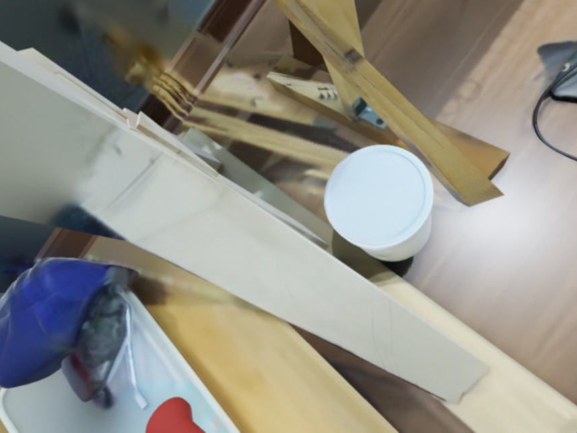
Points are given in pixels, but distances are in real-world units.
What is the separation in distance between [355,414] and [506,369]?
0.234 m

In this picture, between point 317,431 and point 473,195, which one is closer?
point 317,431

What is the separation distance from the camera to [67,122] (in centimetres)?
13.7

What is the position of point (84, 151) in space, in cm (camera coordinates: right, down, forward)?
(-9.1, -2.9, 14.8)

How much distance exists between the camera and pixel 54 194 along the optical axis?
14.9cm

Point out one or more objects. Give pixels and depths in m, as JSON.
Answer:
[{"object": "thin bent rod", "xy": [141, 398], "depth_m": 0.260}, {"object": "wooden frame stand", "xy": [356, 109], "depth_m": 0.448}, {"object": "blue cloth", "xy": [27, 350], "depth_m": 0.270}]

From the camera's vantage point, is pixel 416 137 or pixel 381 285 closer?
pixel 416 137

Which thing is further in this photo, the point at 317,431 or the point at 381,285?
the point at 381,285

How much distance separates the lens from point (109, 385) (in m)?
0.281

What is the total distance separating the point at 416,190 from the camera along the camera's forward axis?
31.3cm

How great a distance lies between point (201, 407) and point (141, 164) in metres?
0.182

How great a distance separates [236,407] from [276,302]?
80 mm

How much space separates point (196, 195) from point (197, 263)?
45 millimetres

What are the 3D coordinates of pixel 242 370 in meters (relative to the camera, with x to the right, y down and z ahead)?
(-0.034, 0.115, 0.244)

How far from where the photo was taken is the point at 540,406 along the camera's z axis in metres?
0.321

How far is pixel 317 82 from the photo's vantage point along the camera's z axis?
51.1cm

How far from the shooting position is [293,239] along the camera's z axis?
9.88 inches

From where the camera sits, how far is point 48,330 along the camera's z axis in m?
0.265
